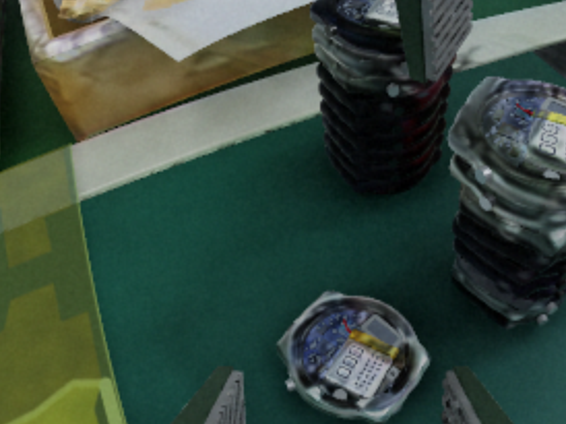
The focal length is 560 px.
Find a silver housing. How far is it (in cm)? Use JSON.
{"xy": [372, 383], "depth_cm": 17.6}
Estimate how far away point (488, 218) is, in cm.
14.8
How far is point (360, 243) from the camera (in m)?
0.225
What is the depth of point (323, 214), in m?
0.235
